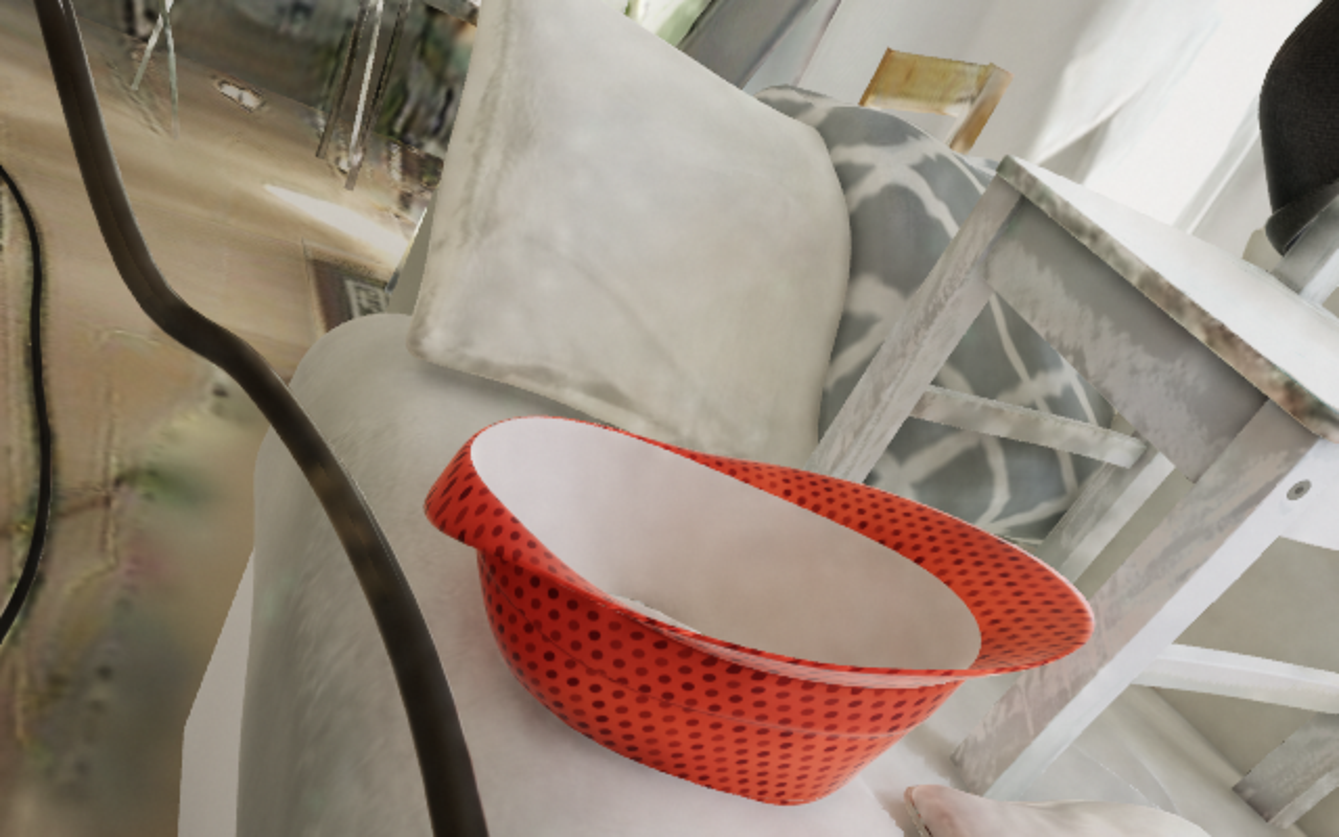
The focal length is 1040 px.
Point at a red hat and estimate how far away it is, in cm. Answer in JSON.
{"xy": [777, 693], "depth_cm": 35.6}
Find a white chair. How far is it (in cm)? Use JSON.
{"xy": [1258, 434], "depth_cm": 44.1}
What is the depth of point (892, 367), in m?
0.659
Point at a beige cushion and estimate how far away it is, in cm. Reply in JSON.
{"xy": [676, 229], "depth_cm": 70.2}
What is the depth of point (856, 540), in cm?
48.3
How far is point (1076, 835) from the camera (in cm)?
44.2
